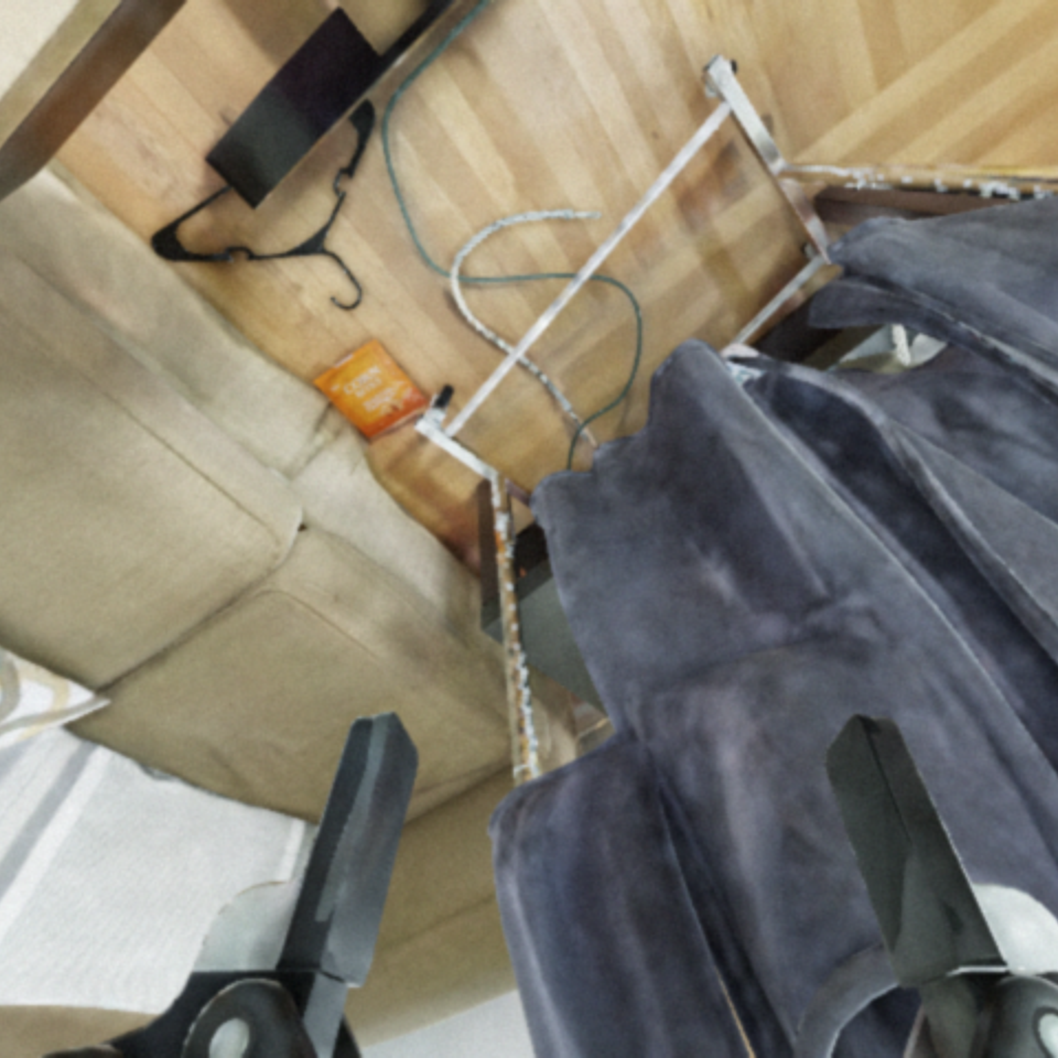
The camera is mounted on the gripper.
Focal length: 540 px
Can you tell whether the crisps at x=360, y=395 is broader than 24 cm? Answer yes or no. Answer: no
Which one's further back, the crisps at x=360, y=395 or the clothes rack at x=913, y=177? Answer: crisps
